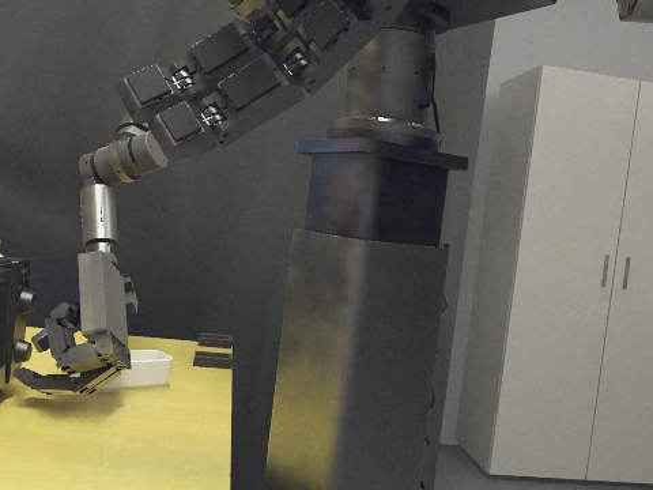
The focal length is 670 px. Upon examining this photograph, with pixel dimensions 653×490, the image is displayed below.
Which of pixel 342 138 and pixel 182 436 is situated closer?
pixel 342 138

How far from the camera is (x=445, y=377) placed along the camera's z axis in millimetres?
2094

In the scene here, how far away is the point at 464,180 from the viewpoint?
206.6cm

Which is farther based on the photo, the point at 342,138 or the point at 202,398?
the point at 202,398

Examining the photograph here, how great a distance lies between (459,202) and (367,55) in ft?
4.53

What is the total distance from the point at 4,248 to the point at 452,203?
1308 mm

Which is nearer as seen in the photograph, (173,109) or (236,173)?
(173,109)

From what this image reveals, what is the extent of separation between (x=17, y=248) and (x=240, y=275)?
0.62 m

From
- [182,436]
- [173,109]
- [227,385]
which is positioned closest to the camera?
[173,109]

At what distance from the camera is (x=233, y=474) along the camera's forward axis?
2007 mm

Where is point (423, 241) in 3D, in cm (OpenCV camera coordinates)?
(11.0, -0.4, 75.6)

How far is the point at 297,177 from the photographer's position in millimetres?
1979

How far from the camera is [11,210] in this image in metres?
1.86

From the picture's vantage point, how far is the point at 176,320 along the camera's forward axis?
6.363ft

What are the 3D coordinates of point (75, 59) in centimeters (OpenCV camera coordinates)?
(-68.2, -50.5, 183.4)

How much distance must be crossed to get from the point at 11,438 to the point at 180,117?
64.8 centimetres

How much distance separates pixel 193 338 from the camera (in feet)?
6.38

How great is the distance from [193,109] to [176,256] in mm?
1585

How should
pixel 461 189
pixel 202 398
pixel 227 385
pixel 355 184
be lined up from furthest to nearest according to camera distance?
pixel 461 189 → pixel 227 385 → pixel 202 398 → pixel 355 184

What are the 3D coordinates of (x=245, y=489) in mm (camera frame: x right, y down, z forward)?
(-242, 732, 2014)

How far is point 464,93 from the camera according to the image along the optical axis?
2.05 metres

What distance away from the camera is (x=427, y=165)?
74.8 centimetres

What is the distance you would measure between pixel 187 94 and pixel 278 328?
167.3 cm
